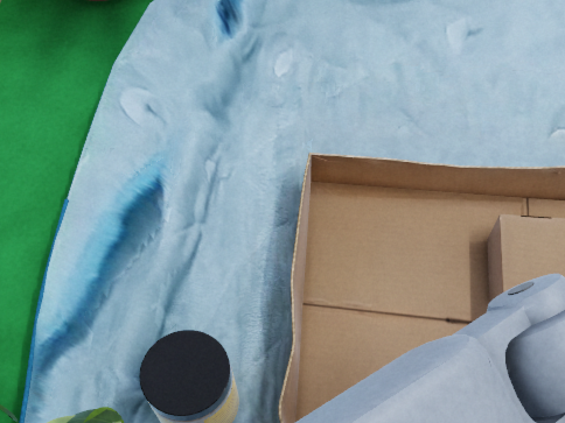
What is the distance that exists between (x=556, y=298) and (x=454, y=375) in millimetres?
100

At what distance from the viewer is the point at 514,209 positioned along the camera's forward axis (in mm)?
845

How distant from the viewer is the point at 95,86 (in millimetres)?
1000

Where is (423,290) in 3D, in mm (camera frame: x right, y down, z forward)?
(160, 90, 797)

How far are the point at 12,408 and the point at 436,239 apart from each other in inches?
19.91

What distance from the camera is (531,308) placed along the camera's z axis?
1.465 ft

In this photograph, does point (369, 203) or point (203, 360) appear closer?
point (203, 360)

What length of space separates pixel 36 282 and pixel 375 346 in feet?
1.313

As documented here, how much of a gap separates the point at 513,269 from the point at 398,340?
144mm

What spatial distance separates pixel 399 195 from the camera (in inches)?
33.84

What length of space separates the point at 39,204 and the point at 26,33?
304mm

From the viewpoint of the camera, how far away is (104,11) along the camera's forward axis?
3.542 ft

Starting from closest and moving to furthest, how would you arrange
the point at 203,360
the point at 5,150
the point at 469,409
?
the point at 469,409, the point at 203,360, the point at 5,150

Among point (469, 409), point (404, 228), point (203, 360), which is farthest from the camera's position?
point (404, 228)

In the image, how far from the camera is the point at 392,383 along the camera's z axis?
0.394 meters

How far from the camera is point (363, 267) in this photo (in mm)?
814

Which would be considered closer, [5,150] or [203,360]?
[203,360]

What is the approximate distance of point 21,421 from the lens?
0.700m

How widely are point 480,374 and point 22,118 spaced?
2.512 feet

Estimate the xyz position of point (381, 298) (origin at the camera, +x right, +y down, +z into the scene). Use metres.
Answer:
(0.111, 0.099, 0.794)

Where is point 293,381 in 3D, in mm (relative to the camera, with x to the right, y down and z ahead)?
(11, 173, 712)

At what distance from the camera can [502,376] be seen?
42.7 cm
